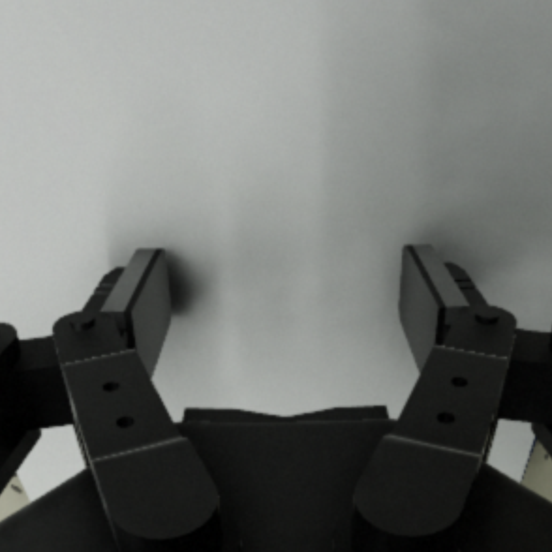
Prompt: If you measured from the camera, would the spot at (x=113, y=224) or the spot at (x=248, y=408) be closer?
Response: The spot at (x=113, y=224)

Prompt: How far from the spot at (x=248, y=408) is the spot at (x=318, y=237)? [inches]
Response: 2.2 in

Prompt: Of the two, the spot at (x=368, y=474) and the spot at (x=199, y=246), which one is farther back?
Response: The spot at (x=199, y=246)

